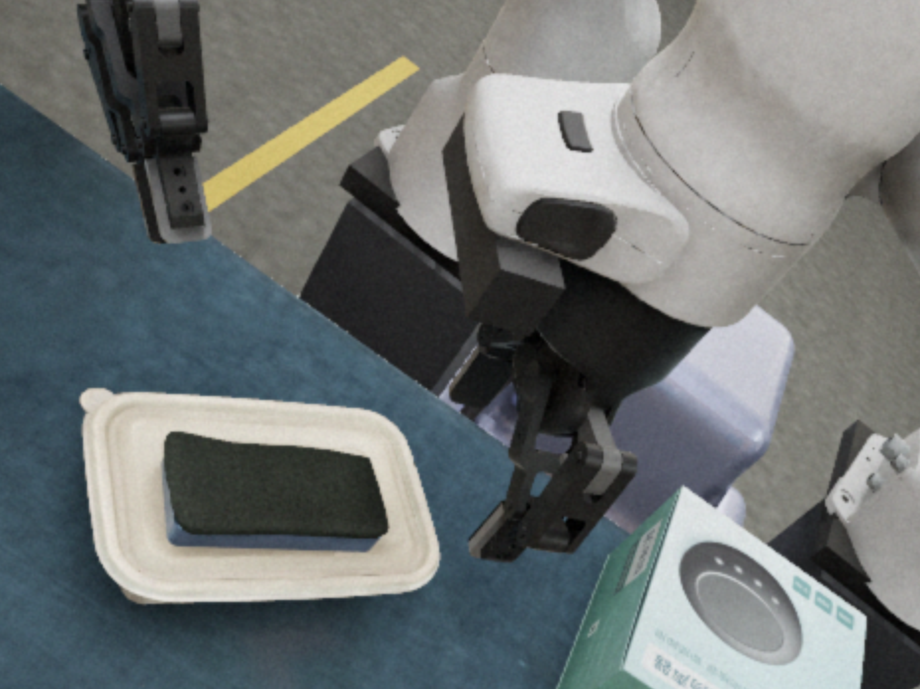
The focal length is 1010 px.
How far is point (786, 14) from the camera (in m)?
0.298
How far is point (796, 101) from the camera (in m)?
0.308
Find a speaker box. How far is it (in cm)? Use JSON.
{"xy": [740, 682], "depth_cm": 60.2}
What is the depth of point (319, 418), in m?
0.601
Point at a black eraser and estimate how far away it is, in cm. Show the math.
Position in the image: (291, 488)
Edges: (162, 487), (383, 500)
Span in the image = sqrt((383 - 162)**2 + (500 - 487)**2) = 221 px
Real span ~ 11.4 cm
Distance = focal length * real span / span in the image = 1010 * 11.4 / 221 = 52.1 cm
